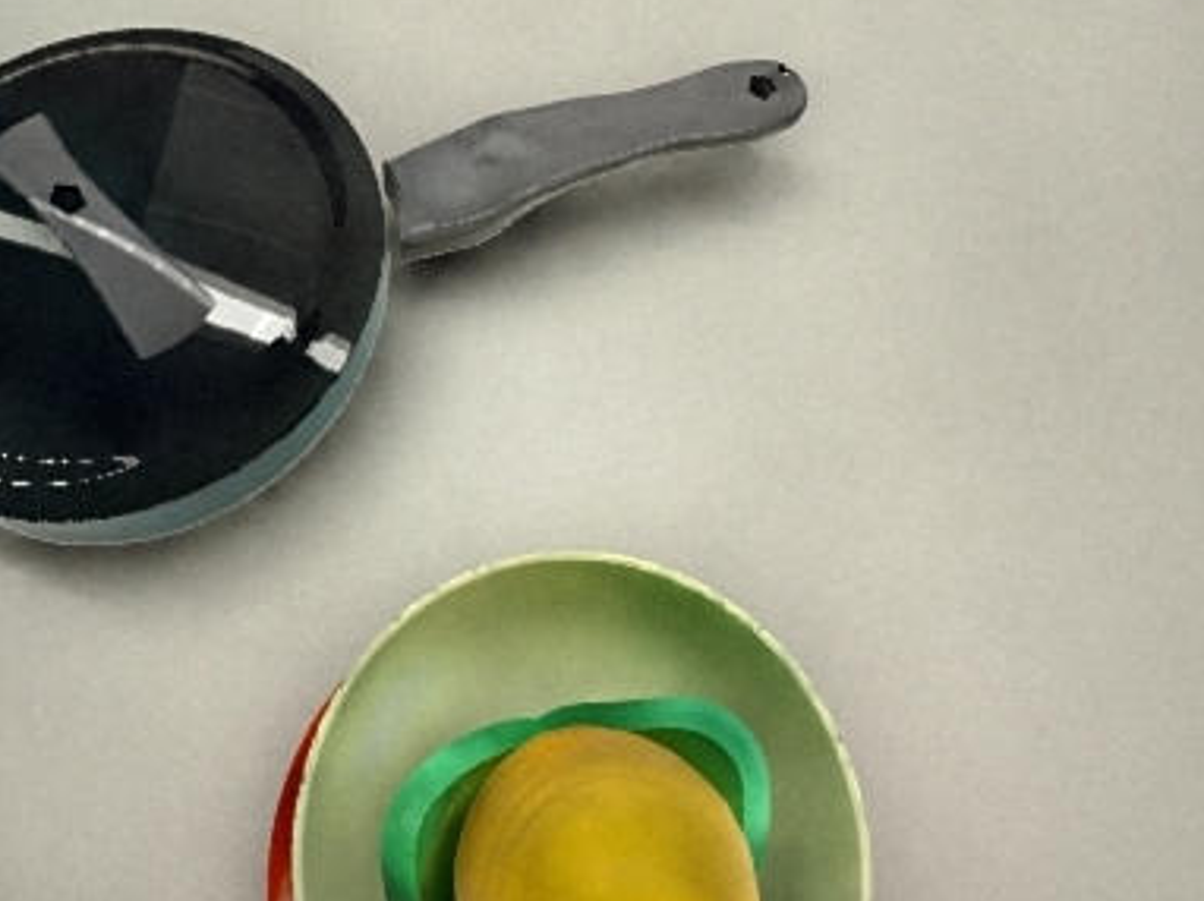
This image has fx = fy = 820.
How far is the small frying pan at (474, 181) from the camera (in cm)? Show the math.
Actual span ~ 9.4 cm
Opposite edges: (394, 212), (787, 69)
Span in pixels = sqrt((787 - 394)**2 + (212 - 69)**2) = 418 px
Distance from the camera = focal length * actual span / span in pixels = 820 * 9.4 / 418 = 18.4 cm
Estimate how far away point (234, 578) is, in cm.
17.4
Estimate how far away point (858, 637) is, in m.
0.167
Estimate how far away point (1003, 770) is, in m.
0.158
